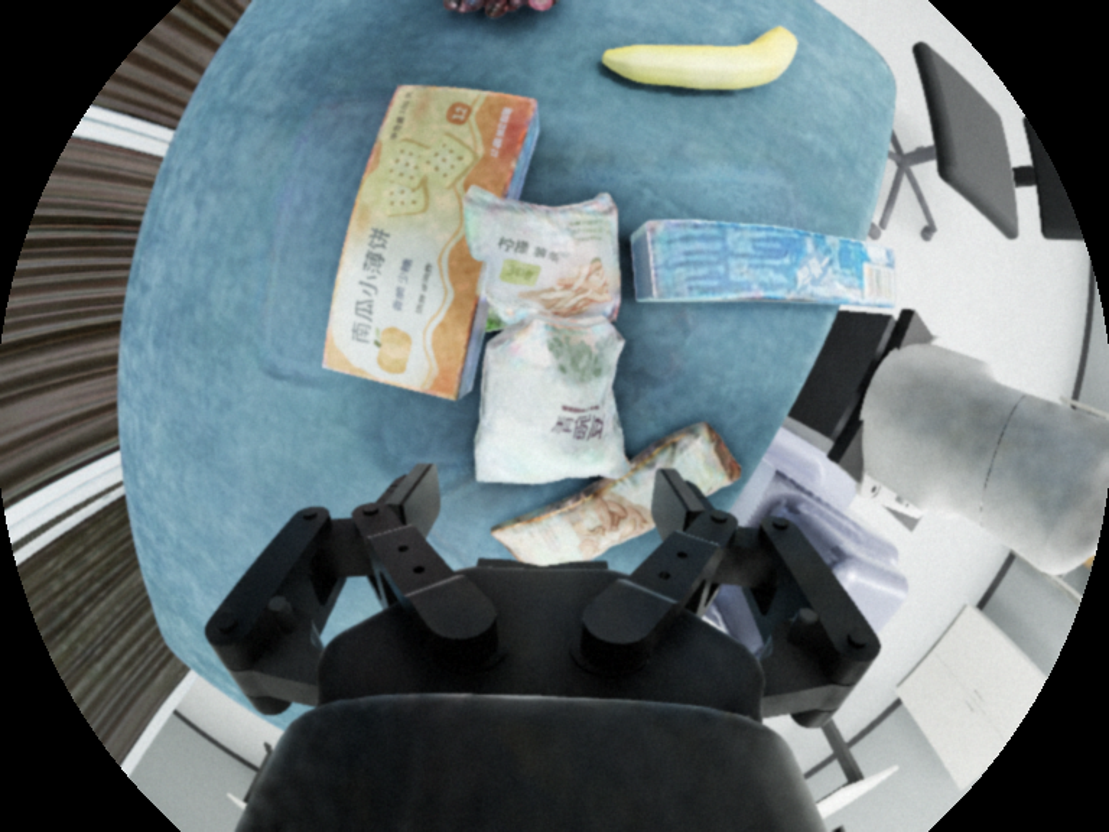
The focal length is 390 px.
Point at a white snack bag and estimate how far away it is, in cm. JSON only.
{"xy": [572, 402], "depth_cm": 22.2}
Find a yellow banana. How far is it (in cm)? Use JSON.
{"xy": [656, 64], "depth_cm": 18.3}
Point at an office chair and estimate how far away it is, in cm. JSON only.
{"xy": [874, 230], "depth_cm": 82.7}
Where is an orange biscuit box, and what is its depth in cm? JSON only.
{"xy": [433, 311], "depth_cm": 21.4}
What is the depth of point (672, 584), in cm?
6.9
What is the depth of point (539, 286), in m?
0.22
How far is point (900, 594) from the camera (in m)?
0.32
